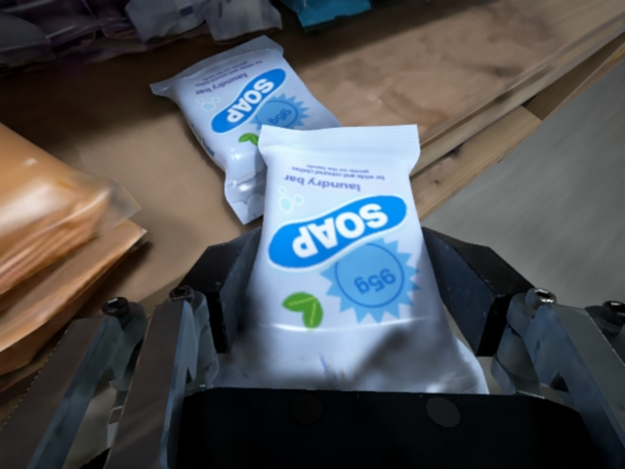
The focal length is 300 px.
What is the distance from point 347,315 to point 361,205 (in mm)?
48

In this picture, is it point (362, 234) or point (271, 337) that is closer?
point (271, 337)

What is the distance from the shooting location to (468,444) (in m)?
0.039

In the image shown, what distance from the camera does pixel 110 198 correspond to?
0.106 meters

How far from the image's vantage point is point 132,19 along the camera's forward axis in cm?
20.7

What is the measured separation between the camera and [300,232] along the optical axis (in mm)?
112

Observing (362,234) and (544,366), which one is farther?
(362,234)

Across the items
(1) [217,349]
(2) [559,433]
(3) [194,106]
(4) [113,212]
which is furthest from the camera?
(3) [194,106]

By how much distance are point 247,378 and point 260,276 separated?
32 millimetres

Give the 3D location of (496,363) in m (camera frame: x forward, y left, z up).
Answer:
(0.073, -0.045, -0.032)

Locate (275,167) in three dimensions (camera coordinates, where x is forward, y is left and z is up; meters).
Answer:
(0.134, 0.016, 0.030)

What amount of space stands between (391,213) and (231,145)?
0.335ft

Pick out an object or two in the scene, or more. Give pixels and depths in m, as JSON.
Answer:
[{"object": "white soap packet", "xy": [231, 92], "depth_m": 0.190}]

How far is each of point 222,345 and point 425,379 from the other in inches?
2.63

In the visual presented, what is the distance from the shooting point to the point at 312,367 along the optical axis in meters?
0.090

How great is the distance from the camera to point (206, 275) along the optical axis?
0.082 m

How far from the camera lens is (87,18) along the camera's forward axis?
0.204 m

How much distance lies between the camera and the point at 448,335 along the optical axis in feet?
0.327
